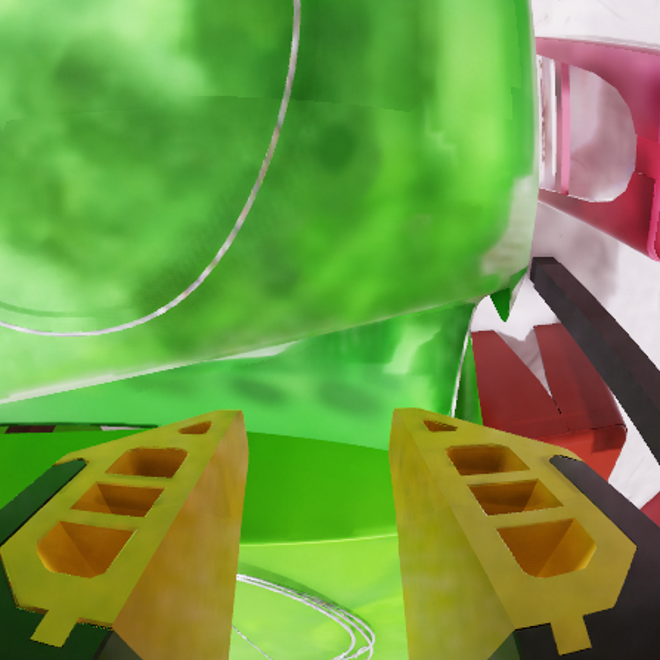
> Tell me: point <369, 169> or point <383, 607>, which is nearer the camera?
Of point <369, 169> and point <383, 607>, the one in front from the camera's view is point <369, 169>.
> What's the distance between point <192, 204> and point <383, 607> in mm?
Point <192, 204> and point <383, 607> sit about 264 mm from each other.
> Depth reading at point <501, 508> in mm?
Point <501, 508> is at a depth of 63 mm.
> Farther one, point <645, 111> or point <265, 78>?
Of the pair point <645, 111> and point <265, 78>, the one farther out is point <645, 111>.
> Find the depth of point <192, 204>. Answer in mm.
From the viewpoint of this photo, point <192, 204> is 116 mm away.
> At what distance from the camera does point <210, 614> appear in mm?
The depth of point <210, 614> is 64 mm.
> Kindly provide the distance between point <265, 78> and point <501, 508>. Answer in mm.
The direct distance between point <265, 78> and point <501, 508> works out to 99 mm.
